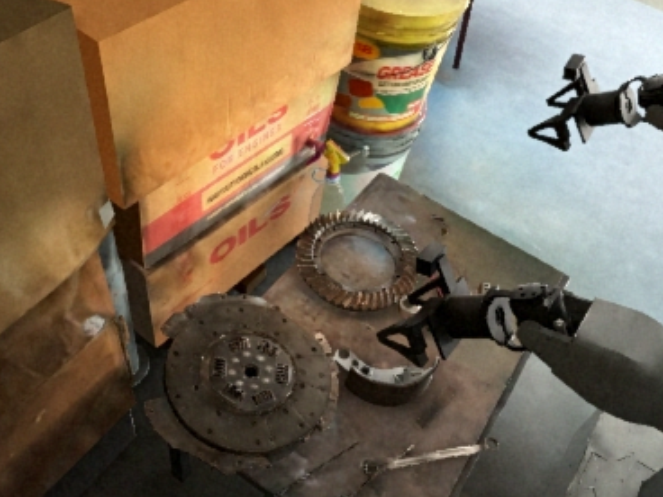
As far as I can tell, point (262, 319) is 130.1cm from the camera.
As far as I can tell, the clutch pressure plate seen at (172, 425) is 112.9cm from the camera.
As far as I can tell, the brake shoe seen at (381, 388) is 125.5cm from the camera.
As far as I can tell, point (24, 485) is 111.6cm from the camera.
